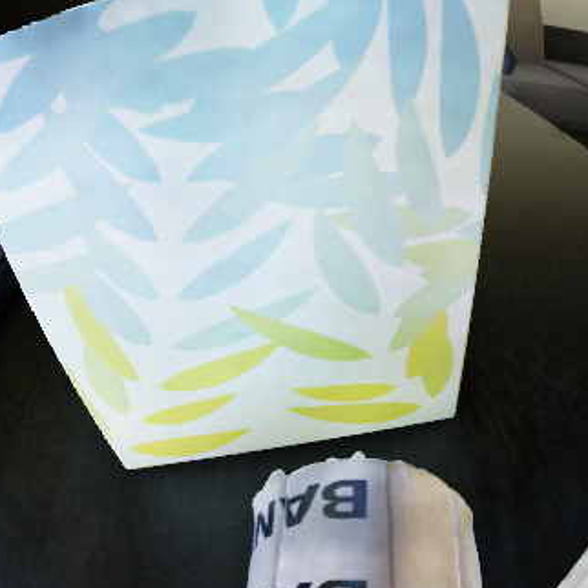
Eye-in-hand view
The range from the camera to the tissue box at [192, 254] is 10.8 cm.
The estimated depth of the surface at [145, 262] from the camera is 10.8 cm.
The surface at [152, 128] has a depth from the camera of 9.1 cm.
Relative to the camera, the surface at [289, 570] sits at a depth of 7.1 cm.
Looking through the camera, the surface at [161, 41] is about 8.1 cm away.
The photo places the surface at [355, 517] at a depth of 7.4 cm.
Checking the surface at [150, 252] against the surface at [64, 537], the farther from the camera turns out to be the surface at [64, 537].
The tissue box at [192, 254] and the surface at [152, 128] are 3.0 cm apart.
